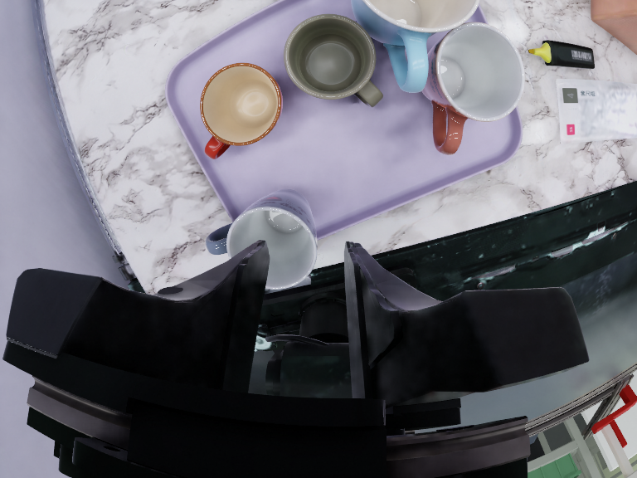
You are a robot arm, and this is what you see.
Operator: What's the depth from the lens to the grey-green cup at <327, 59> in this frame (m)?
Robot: 0.232 metres
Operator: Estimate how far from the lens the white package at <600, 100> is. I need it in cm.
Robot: 21.6 centimetres
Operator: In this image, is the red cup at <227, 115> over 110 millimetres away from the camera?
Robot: yes
